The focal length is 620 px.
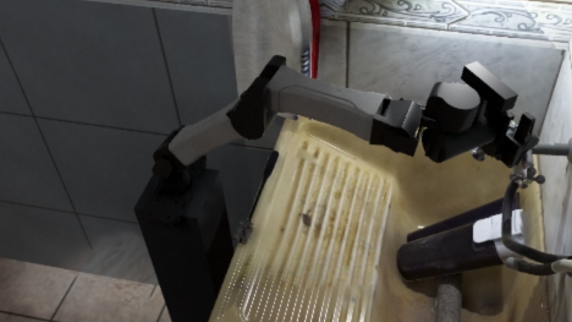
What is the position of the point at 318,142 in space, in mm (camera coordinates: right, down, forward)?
(79, -45, 1499)

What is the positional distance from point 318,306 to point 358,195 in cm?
32.1

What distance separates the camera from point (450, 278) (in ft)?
4.615

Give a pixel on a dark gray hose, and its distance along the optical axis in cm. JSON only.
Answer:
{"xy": [507, 219], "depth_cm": 111.1}

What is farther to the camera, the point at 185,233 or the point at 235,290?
the point at 185,233

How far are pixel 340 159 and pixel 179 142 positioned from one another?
1.475ft

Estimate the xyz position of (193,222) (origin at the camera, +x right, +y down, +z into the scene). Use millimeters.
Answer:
(-190, 126, 1296)

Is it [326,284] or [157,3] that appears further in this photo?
[157,3]

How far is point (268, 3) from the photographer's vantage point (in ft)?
3.939

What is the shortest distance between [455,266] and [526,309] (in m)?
0.206

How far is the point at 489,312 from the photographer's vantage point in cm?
139.2

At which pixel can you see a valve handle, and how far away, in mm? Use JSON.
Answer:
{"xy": [527, 179], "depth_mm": 1009}

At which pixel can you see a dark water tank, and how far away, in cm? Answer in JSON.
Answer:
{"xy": [438, 257], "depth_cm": 138.0}

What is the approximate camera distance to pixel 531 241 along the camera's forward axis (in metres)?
1.238

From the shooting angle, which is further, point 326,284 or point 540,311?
point 326,284

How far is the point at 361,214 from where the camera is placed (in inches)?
55.07

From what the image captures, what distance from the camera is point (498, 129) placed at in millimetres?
941

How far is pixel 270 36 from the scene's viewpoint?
1.251 m

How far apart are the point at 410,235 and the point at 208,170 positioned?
52.8 centimetres

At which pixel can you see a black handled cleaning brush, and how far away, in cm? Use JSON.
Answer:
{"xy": [242, 238], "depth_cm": 121.9}

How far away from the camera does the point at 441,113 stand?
0.878 m
